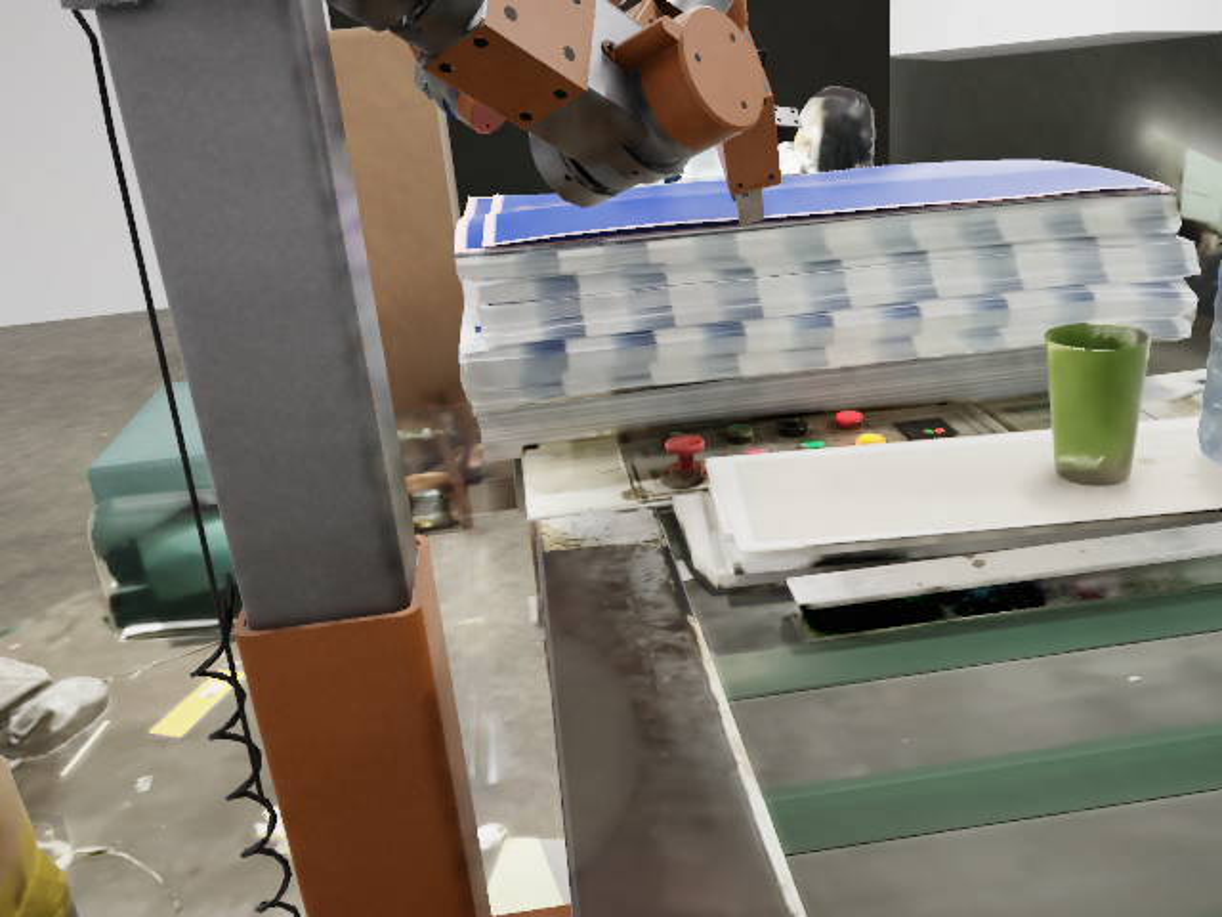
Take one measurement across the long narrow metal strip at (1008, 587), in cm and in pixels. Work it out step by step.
Actual size ≈ 4.5 cm
Edge pixels: (1003, 550), (1012, 611)
Apparent size = √((1012 - 1003)² + (611 - 550)²) = 62 px
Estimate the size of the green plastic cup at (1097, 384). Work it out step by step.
Actual size ≈ 13.3 cm
Edge pixels: (1097, 323), (1097, 487)
Apparent size = 487 - 323 = 164 px
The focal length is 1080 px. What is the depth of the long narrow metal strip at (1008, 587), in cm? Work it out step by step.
Depth = focal length · actual size / apparent size = 1080 · 4.5 / 62 = 78.4 cm
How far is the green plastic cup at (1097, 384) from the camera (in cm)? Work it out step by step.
Depth = focal length · actual size / apparent size = 1080 · 13.3 / 164 = 87.6 cm
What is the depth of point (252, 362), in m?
0.73
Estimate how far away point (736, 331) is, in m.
1.04
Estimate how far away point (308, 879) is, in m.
0.88
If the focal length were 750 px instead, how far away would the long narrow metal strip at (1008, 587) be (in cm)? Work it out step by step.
Depth = focal length · actual size / apparent size = 750 · 4.5 / 62 = 54.4 cm
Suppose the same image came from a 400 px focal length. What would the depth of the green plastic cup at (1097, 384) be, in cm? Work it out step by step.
Depth = focal length · actual size / apparent size = 400 · 13.3 / 164 = 32.4 cm
